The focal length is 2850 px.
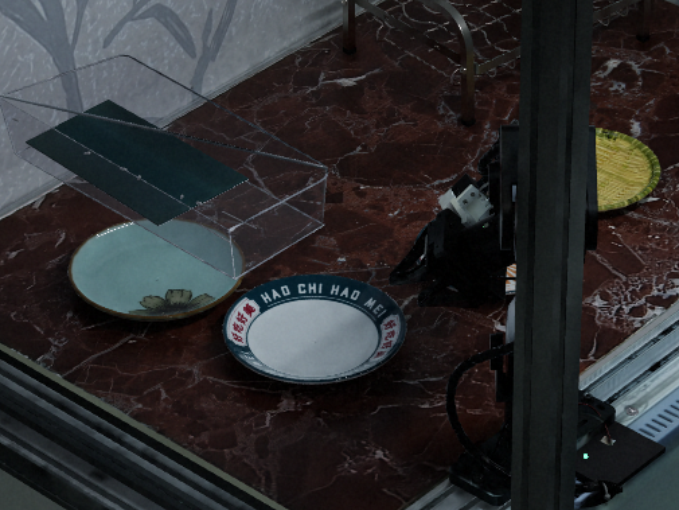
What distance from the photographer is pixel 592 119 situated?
11.634ft

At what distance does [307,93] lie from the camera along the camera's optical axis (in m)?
3.600

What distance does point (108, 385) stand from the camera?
310.7 cm

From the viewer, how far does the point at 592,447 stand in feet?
9.825

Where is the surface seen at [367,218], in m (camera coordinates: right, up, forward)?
(0.033, 0.043, 3.369)

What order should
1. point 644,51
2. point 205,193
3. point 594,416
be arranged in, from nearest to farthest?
point 205,193 → point 594,416 → point 644,51

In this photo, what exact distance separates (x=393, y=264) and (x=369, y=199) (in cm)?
13.7

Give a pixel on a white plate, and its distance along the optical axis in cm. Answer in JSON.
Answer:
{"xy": [331, 310], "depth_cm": 320.3}

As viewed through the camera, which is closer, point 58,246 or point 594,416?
point 594,416

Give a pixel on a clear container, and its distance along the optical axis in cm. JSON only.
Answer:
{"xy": [268, 218], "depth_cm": 267.9}

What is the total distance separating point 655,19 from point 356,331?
80.2cm

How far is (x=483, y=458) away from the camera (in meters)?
2.920

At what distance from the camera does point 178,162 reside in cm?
283.3

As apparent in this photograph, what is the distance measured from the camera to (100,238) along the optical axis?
3.301 meters

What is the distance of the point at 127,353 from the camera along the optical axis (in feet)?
10.353

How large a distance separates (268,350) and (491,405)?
0.848 ft

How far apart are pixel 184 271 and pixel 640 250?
52.8 cm

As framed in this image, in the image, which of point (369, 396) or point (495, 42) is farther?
point (495, 42)

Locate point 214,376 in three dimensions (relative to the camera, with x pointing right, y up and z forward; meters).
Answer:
(-0.137, -0.132, 3.120)
